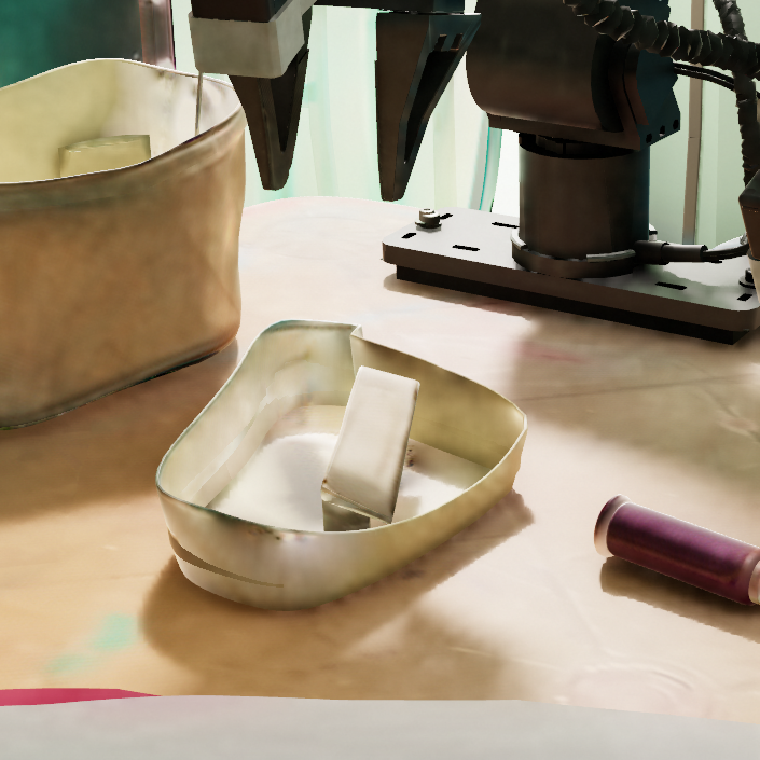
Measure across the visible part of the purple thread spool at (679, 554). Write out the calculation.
True size ≈ 2.0 cm
Edges: (672, 577), (691, 522)
Size in the image = √((691 − 672)² + (577 − 522)²) = 58 px
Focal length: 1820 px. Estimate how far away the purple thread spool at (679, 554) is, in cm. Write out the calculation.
Distance = focal length × true size ÷ size in the image = 1820 × 2.0 ÷ 58 = 62.8 cm
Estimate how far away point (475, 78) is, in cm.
85.0
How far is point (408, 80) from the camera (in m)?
0.68
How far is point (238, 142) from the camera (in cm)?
81.3
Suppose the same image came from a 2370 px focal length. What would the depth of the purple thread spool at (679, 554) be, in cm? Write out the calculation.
Distance = focal length × true size ÷ size in the image = 2370 × 2.0 ÷ 58 = 81.7 cm
